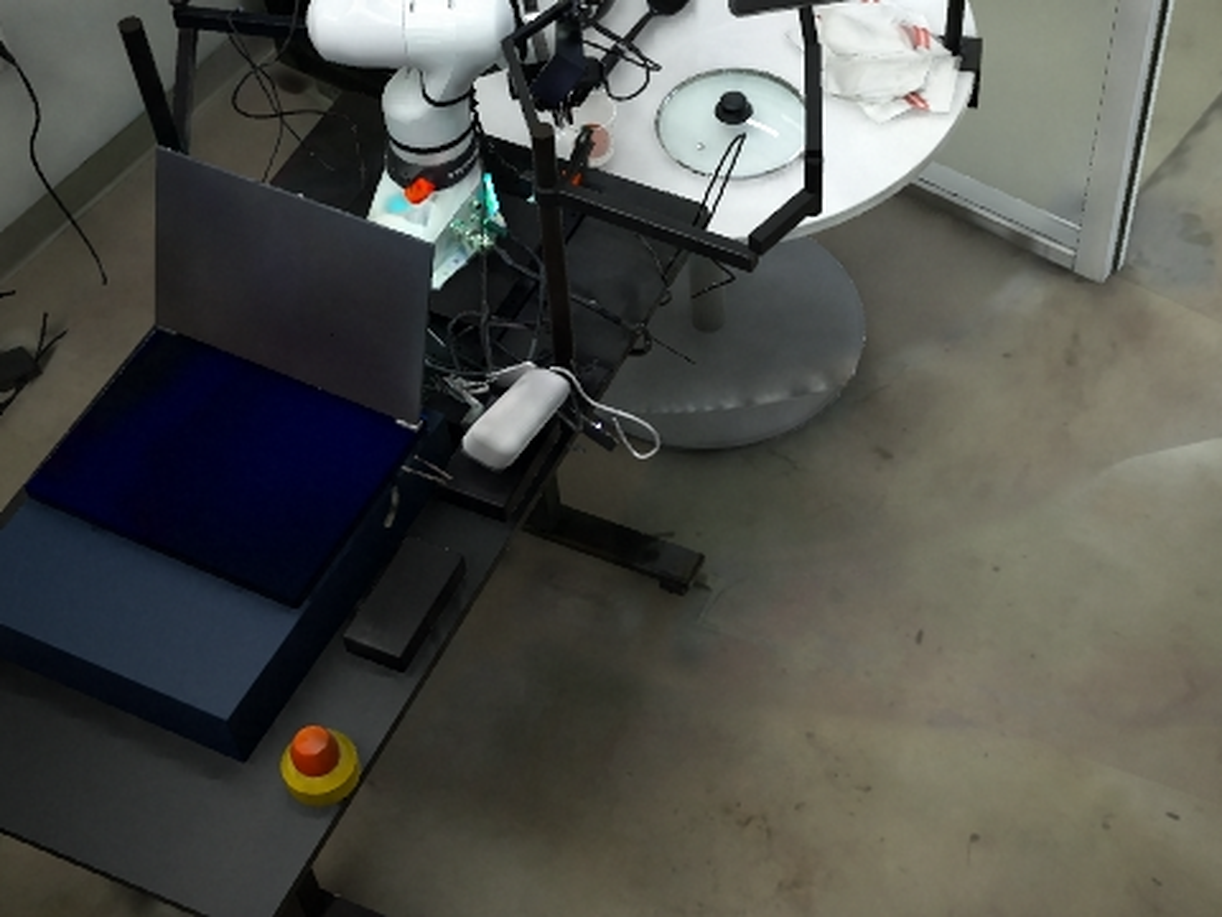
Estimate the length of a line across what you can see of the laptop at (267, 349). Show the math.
Physical span ≈ 44.6 cm
Opposite edges: (185, 562), (324, 204)
Span in pixels = sqrt((324 - 185)^2 + (562 - 204)^2) = 384 px
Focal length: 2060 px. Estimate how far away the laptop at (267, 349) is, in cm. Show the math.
Depth = focal length * physical span / span in pixels = 2060 * 44.6 / 384 = 239.3 cm
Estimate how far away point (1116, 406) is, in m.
3.841
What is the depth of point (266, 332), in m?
2.518
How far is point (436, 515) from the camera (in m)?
2.583
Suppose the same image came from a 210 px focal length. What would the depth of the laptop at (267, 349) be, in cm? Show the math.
Depth = focal length * physical span / span in pixels = 210 * 44.6 / 384 = 24.4 cm
